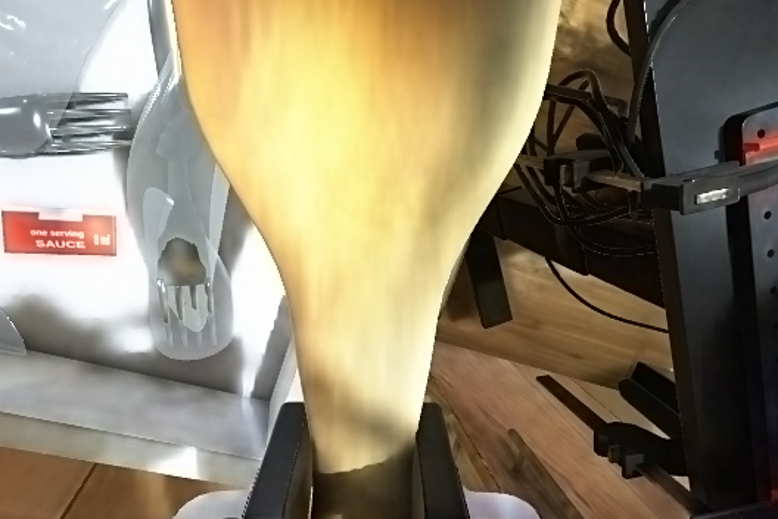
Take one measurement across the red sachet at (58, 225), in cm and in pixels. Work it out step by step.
Physical size ≈ 2.4 cm
Endpoints: (58, 254), (59, 208)
Size in the image = sqrt((59 - 58)^2 + (254 - 208)^2) = 46 px
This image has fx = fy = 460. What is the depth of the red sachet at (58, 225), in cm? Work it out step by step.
Distance = focal length * physical size / size in the image = 460 * 2.4 / 46 = 24.0 cm
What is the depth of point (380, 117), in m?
0.091
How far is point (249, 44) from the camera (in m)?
0.085
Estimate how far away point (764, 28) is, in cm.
27.1
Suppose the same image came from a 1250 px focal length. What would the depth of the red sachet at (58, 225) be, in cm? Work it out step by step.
Distance = focal length * physical size / size in the image = 1250 * 2.4 / 46 = 65.2 cm
